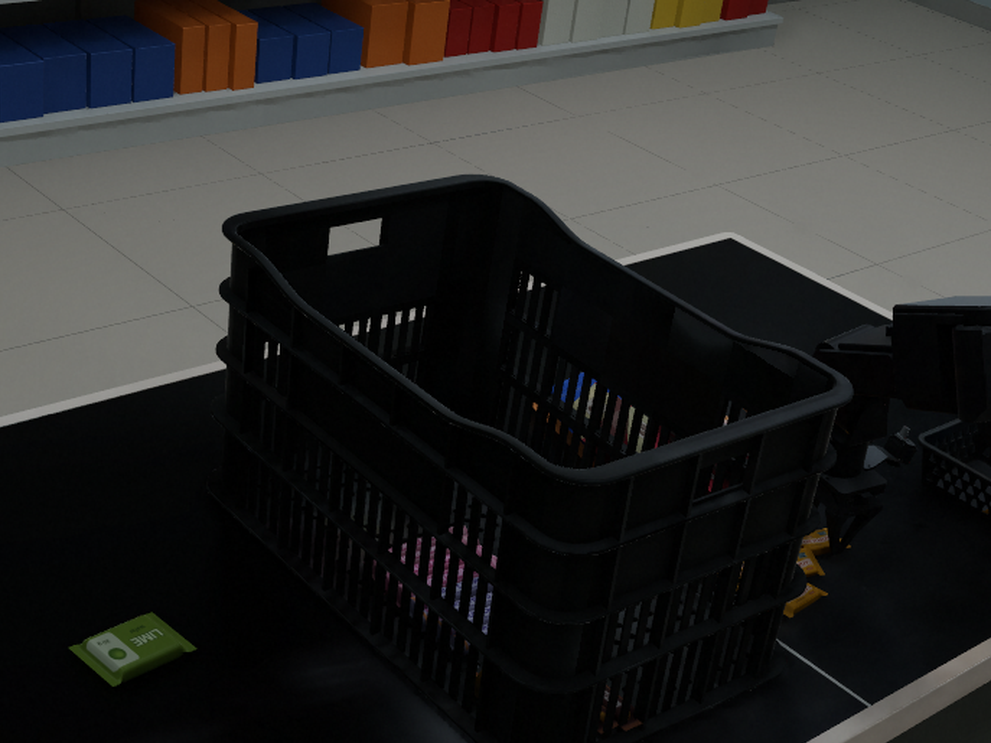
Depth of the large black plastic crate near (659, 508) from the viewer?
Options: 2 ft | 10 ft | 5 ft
5 ft
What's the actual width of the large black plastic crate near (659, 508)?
2 ft
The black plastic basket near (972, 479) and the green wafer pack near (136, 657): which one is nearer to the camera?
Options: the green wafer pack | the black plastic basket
the green wafer pack
